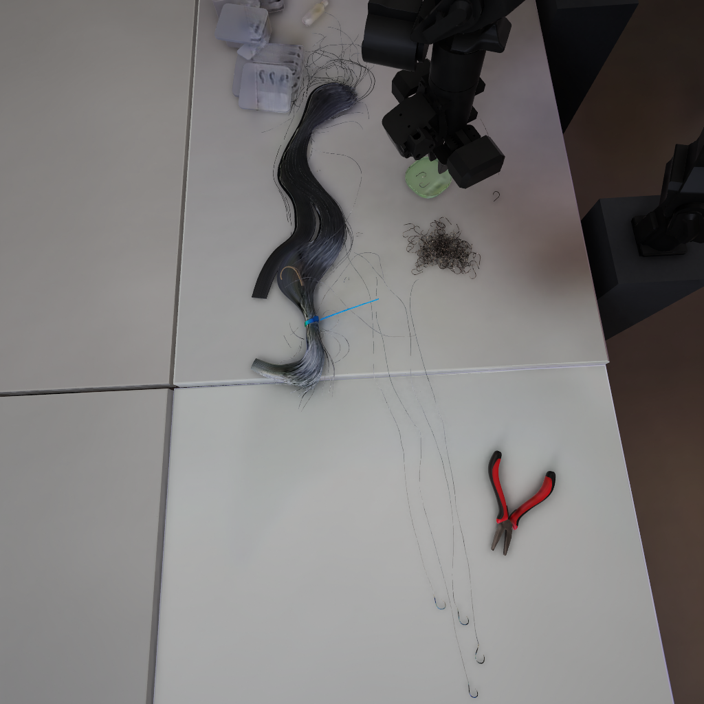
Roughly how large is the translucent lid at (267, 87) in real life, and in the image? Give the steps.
Physical size ≈ 8.8 cm
Edge pixels: (240, 85), (292, 90)
Size in pixels = √((292 − 240)² + (90 − 85)²) = 52 px
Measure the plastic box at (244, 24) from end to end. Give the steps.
Physical size ≈ 8.2 cm
Edge pixels: (218, 20), (264, 27)
Size in pixels = √((264 − 218)² + (27 − 20)²) = 47 px
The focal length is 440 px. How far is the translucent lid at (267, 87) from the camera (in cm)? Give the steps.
Depth = focal length × physical size ÷ size in pixels = 440 × 8.8 ÷ 52 = 74.5 cm
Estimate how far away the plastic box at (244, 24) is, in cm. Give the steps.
Depth = focal length × physical size ÷ size in pixels = 440 × 8.2 ÷ 47 = 76.8 cm
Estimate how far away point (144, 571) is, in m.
0.543
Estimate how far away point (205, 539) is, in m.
0.559
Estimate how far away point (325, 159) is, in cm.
69.5
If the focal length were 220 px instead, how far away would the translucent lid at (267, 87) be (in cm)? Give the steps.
Depth = focal length × physical size ÷ size in pixels = 220 × 8.8 ÷ 52 = 37.2 cm
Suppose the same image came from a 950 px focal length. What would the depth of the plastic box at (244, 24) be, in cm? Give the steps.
Depth = focal length × physical size ÷ size in pixels = 950 × 8.2 ÷ 47 = 165.7 cm
